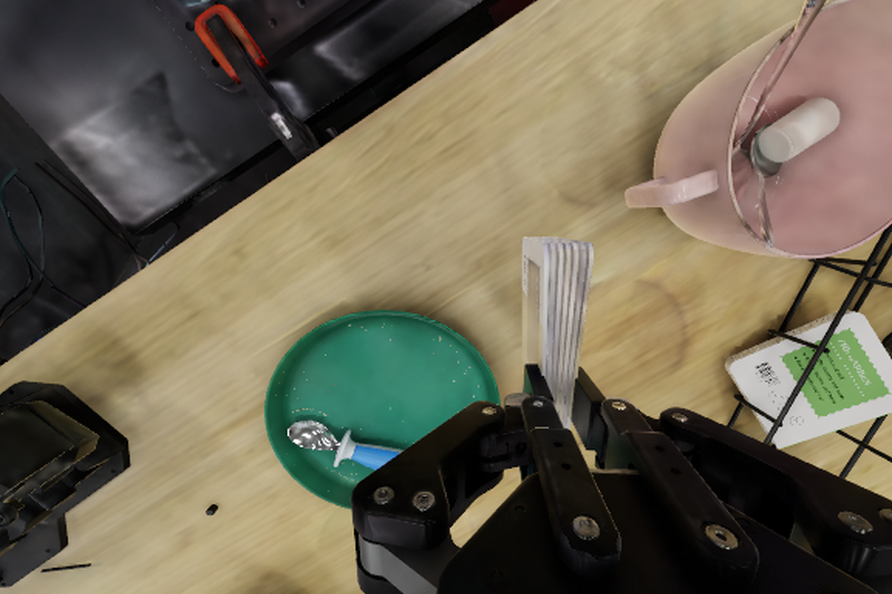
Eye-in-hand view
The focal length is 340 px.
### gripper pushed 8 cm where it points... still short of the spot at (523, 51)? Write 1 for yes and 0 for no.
1

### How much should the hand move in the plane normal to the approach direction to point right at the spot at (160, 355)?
The in-plane displacement from the gripper axis to the spot at (160, 355) amounts to 290 mm left and 23 mm down.

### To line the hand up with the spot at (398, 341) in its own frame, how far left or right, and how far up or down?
Move the gripper 105 mm left and 14 mm down.

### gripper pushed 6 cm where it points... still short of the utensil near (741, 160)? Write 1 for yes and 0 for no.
1

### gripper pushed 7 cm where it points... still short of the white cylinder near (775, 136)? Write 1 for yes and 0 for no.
1

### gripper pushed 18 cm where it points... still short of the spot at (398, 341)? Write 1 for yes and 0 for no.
0

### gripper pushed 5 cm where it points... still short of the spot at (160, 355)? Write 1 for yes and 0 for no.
1

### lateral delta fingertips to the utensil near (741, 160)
My estimate is 145 mm right.

